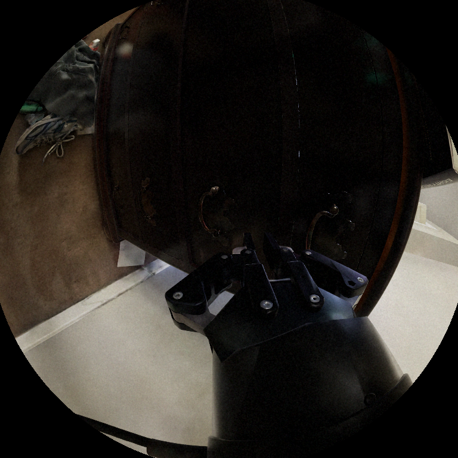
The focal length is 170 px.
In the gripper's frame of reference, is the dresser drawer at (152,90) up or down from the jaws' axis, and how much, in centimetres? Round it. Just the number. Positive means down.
-23
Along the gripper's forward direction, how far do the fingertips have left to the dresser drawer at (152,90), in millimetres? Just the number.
125
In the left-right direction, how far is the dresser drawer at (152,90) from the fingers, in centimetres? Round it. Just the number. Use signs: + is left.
16
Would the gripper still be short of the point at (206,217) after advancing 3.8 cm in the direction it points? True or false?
true
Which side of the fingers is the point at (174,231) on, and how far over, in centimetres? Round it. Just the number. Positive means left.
13
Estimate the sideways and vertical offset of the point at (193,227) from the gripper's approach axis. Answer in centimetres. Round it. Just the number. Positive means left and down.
[8, 2]
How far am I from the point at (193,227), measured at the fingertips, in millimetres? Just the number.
128
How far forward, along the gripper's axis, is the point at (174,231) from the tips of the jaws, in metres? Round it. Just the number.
0.11
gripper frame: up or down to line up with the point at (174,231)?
down
